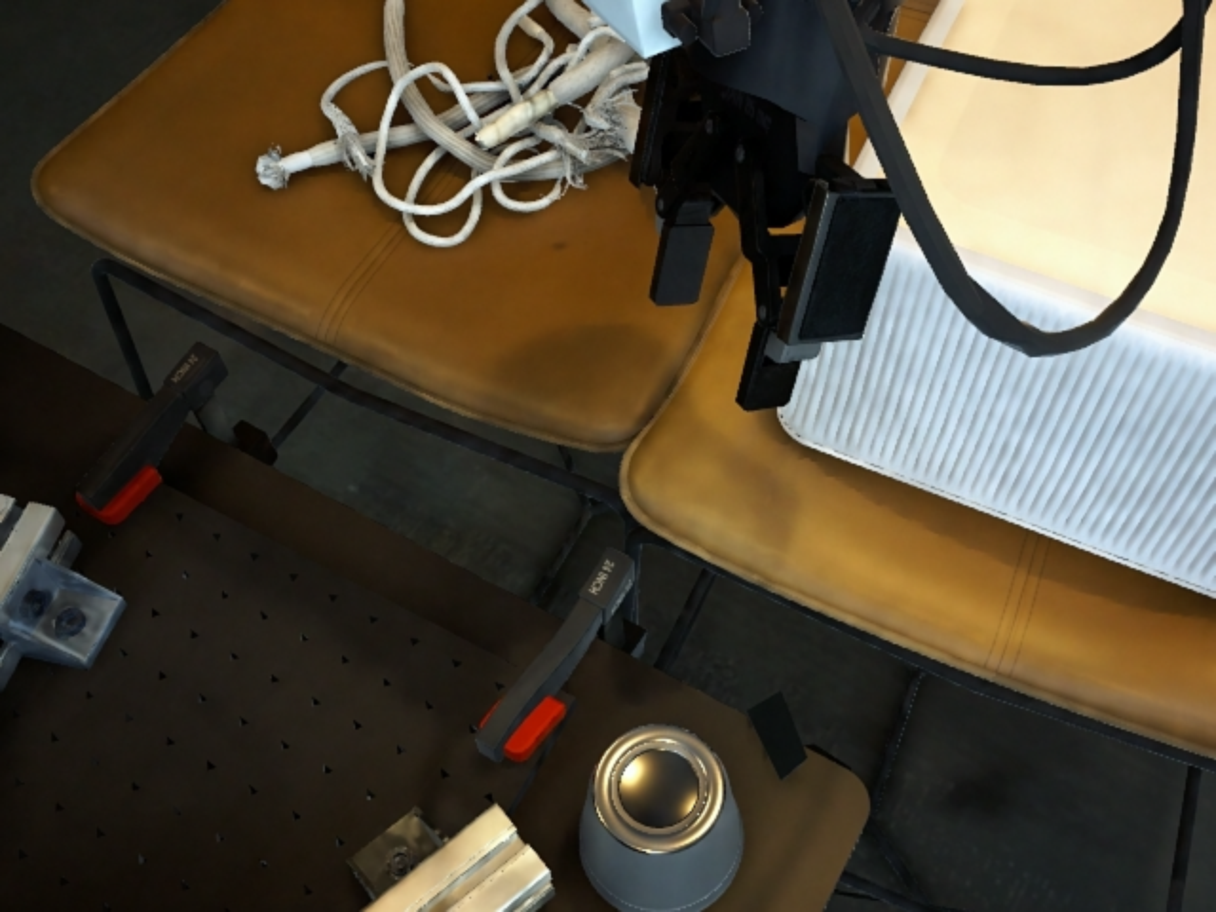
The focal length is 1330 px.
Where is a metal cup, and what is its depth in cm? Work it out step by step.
Pixel: (662, 776)
Opposite edges: (581, 817), (740, 817)
Span in pixels = 740 − 581 = 159 px
Physical span ≈ 7.2 cm
Distance from the camera = focal length × physical span / span in pixels = 1330 × 7.2 / 159 = 60.2 cm
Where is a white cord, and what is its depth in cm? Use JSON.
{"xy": [597, 114], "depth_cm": 86.0}
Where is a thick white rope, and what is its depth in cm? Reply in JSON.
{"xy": [616, 50], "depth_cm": 89.2}
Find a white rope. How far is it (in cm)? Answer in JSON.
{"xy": [422, 114], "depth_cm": 88.7}
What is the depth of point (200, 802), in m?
0.63
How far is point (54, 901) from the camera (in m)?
0.60
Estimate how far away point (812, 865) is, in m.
0.61
